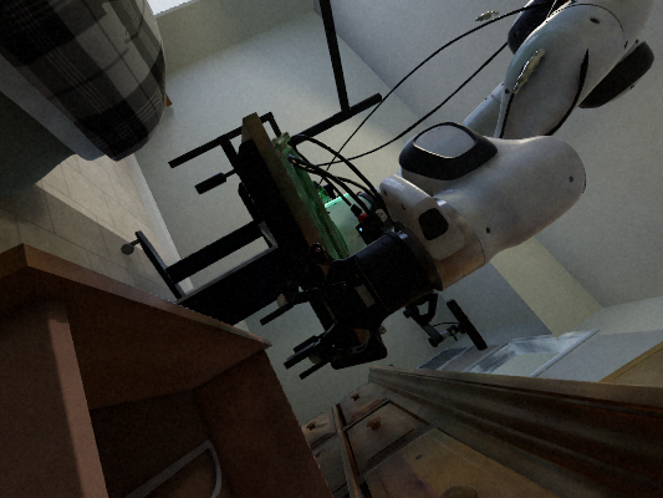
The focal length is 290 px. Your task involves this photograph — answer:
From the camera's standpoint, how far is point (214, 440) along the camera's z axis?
0.50 meters

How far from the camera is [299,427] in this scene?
1.681ft

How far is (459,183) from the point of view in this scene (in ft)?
1.02

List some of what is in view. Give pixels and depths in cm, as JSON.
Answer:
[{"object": "drawer", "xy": [387, 433], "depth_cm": 65.6}, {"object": "white coat hanger", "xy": [169, 472], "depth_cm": 35.1}]

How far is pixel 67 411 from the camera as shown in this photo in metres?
0.10

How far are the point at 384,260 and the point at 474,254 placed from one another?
81 mm

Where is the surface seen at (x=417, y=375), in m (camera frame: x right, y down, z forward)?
(0.222, 0.335, 0.796)

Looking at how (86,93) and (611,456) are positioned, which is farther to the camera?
(86,93)

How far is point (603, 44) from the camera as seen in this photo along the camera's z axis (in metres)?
0.37

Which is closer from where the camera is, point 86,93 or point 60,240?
point 86,93

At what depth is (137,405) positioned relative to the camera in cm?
35.9

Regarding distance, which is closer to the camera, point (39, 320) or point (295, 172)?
point (39, 320)

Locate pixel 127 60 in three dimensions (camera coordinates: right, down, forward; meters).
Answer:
(-0.592, -0.544, 0.794)

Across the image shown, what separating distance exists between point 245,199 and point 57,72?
93.9 cm

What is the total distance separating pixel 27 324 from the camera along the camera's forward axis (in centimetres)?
10.8

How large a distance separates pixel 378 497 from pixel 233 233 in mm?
1399

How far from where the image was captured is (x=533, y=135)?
0.43 m

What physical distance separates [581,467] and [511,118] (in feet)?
1.36
